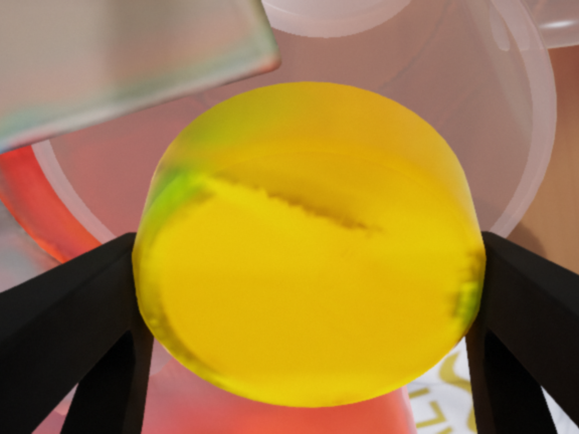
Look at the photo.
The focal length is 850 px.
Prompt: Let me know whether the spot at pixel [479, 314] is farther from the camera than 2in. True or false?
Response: True

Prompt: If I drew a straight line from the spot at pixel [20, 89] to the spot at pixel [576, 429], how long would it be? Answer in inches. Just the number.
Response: 8.0

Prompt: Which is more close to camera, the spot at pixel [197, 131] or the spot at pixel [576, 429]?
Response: spot at pixel [197, 131]

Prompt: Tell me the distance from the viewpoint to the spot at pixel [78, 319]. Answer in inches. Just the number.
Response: 3.3

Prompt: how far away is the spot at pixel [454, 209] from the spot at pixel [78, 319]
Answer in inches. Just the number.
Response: 1.7

